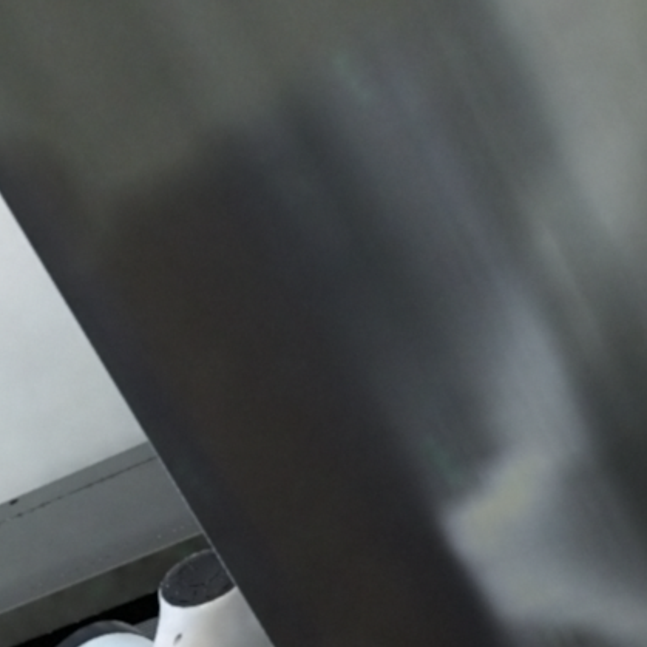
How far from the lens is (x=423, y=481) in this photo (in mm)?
837

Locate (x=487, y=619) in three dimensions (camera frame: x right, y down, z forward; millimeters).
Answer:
(84, 151, 863)

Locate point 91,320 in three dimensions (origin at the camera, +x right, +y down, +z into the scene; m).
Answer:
(-0.114, -0.001, 0.839)

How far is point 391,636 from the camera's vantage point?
34.63 inches

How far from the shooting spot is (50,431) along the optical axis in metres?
1.942

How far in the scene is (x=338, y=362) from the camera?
82.0cm

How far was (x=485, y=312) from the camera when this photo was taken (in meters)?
0.794

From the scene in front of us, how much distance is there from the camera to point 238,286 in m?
0.814

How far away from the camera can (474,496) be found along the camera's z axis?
83.5cm

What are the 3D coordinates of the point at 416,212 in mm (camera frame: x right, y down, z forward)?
(42, -50, 781)

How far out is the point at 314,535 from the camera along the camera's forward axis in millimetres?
863

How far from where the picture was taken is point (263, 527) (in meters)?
0.868
